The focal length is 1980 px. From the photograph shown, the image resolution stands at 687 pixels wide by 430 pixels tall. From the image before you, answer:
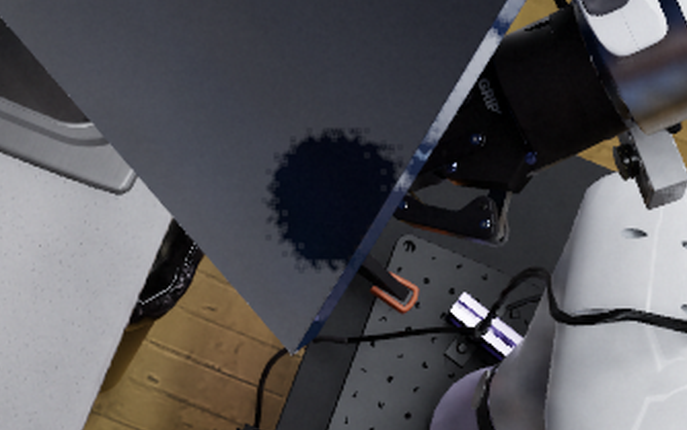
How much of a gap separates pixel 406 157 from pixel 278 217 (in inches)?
6.81

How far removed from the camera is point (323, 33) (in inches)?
33.29

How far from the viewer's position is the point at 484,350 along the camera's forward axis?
70.65 inches

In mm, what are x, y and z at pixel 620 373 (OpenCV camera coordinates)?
(192, 110, 1366)

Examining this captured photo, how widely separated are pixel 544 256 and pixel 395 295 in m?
0.161

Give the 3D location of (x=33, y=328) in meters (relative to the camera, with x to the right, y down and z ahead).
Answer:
(-0.265, 0.097, 1.695)

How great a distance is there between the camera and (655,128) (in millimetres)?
1022

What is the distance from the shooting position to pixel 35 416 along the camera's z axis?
166.9 cm

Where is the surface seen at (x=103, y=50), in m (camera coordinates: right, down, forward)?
(-0.129, -0.089, 1.067)

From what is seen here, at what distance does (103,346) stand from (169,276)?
410 millimetres

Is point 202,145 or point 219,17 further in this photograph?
point 202,145

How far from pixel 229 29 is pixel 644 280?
0.557m

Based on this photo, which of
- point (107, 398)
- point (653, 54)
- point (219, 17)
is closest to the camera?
point (219, 17)

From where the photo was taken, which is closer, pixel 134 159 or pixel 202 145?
pixel 202 145

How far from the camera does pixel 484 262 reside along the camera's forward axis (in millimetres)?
1843

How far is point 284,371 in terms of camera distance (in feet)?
8.645

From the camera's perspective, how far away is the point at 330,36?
842mm

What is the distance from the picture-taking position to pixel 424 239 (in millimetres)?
1839

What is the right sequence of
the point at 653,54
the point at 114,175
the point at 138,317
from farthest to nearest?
the point at 138,317 → the point at 114,175 → the point at 653,54

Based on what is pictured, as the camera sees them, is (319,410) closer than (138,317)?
Yes

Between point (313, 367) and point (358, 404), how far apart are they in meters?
0.054

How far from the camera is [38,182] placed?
174.1 centimetres

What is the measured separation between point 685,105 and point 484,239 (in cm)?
12.6
